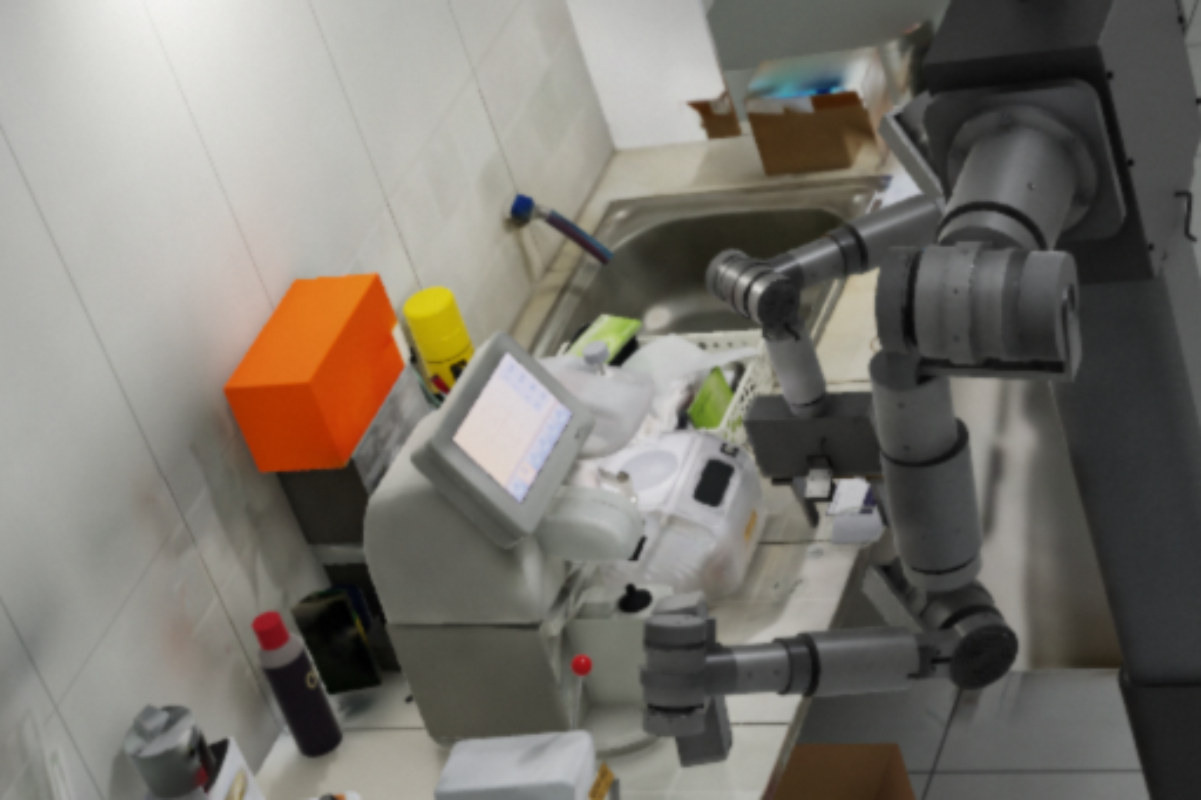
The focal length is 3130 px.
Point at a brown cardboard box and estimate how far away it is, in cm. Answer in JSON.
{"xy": [812, 125], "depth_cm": 412.0}
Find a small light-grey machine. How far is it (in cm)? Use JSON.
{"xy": [528, 780], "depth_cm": 297.9}
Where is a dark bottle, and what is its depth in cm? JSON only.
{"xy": [296, 669], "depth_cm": 338.7}
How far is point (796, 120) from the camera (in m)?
4.122
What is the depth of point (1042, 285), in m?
2.650
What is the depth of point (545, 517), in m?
3.175
